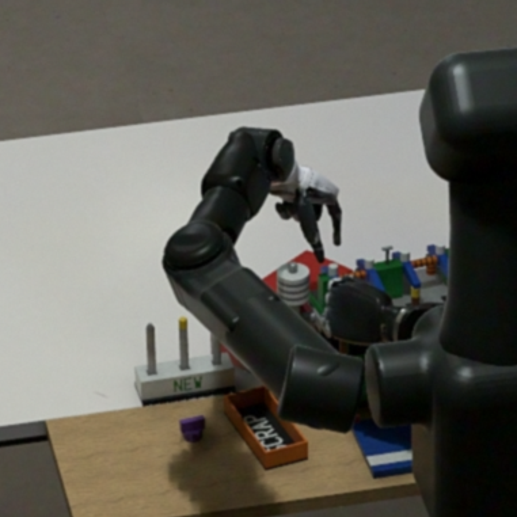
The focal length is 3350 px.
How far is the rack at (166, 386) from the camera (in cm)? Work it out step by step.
Real size ~ 13.8 cm
Edges: (135, 387), (234, 371)
Apparent size = sqrt((234 - 135)**2 + (387 - 371)**2) = 100 px
Distance from the camera = focal length * real size / apparent size = 3350 * 13.8 / 100 = 462.3 cm
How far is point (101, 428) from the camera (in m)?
4.564
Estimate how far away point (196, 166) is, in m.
5.148
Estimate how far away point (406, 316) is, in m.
4.316
